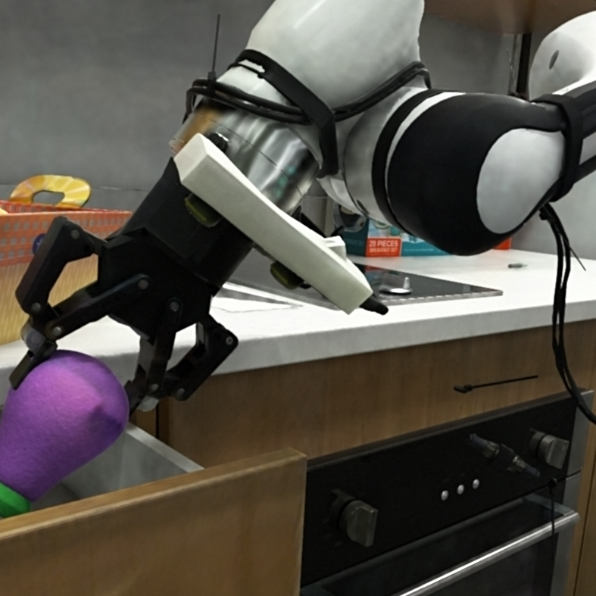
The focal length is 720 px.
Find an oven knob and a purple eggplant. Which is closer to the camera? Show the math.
Oven knob: pixel (550, 449), depth ~ 96.4 cm
Purple eggplant: pixel (36, 417), depth ~ 42.0 cm
Depths: 42.0 < 96.4
Answer: purple eggplant
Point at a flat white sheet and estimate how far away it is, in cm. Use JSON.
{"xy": [227, 301], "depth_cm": 77.5}
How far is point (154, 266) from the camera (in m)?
0.448
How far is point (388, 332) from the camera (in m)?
0.732
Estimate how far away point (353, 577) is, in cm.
77.1
